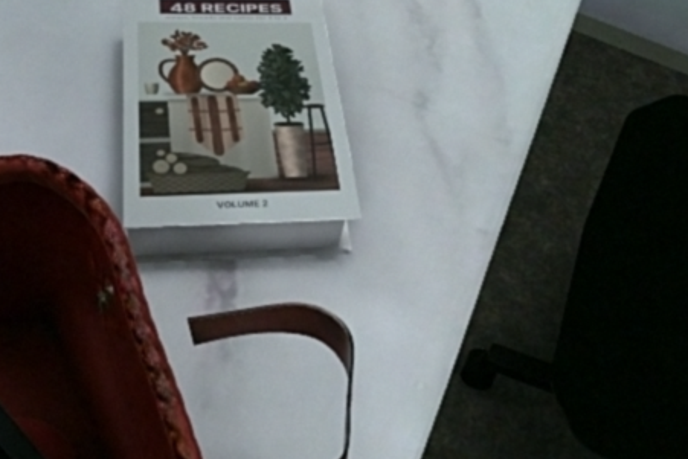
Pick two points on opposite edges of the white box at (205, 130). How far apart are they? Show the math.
Actual size: about 15.4 cm
Opposite edges: (123, 130), (346, 130)
Apparent size = 346 - 123 = 223 px
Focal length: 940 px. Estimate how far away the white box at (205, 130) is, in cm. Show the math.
Depth = focal length * actual size / apparent size = 940 * 15.4 / 223 = 64.9 cm
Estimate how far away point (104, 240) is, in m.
0.446
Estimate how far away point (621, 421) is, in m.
0.918
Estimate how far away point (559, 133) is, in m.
1.773
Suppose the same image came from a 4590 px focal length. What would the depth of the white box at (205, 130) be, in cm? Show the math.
Depth = focal length * actual size / apparent size = 4590 * 15.4 / 223 = 317.0 cm
